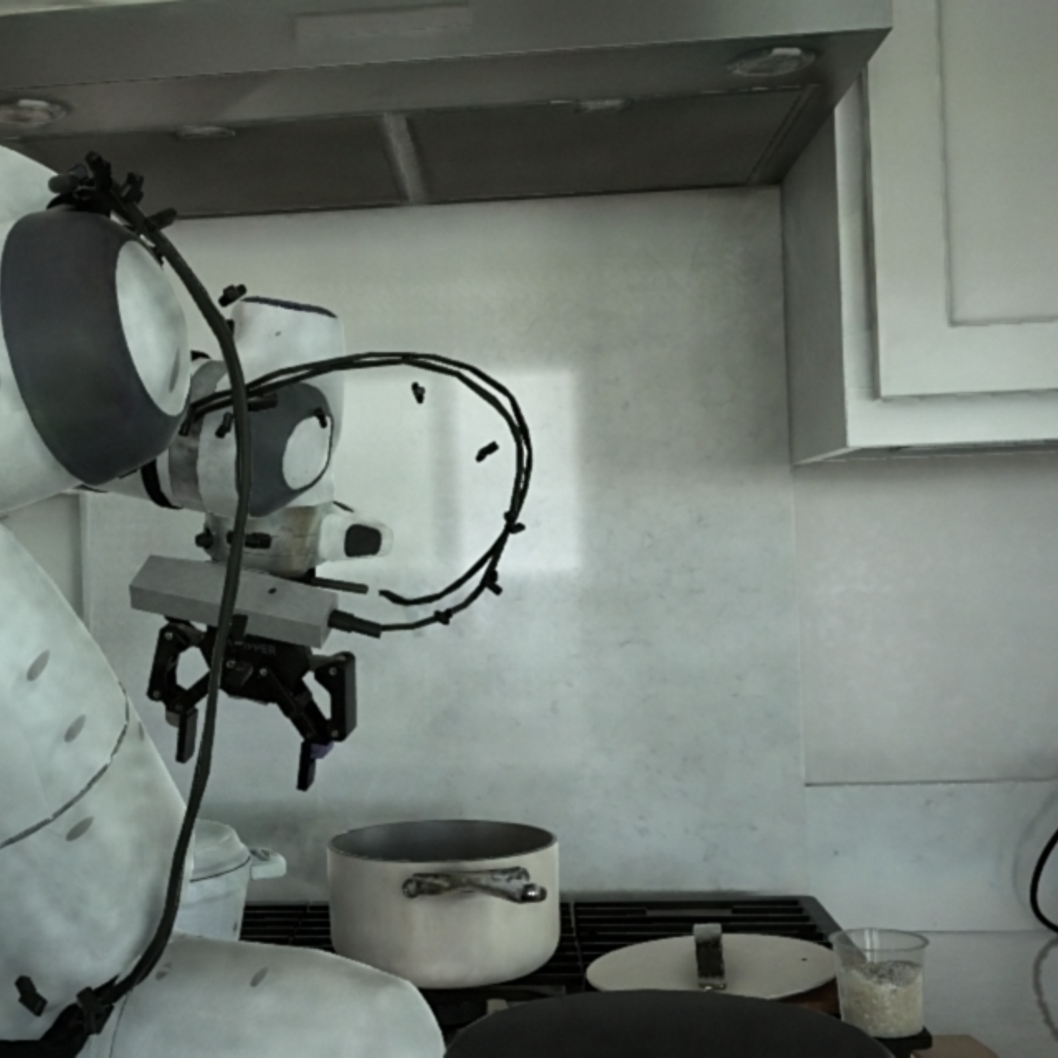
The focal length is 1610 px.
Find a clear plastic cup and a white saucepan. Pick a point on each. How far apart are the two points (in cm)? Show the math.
Clear plastic cup: pixel (870, 954), depth ≈ 114.9 cm
White saucepan: pixel (473, 883), depth ≈ 123.3 cm
Difference across the image ≈ 27.8 cm
Depth difference = 123.3 - 114.9 = 8.4 cm
Distance = sqrt(difference across the image^2 + depth difference^2) = sqrt(27.8^2 + 8.4^2) = 29.0 cm
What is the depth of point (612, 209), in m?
1.698
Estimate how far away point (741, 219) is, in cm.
168.3
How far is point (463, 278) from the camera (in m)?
1.715
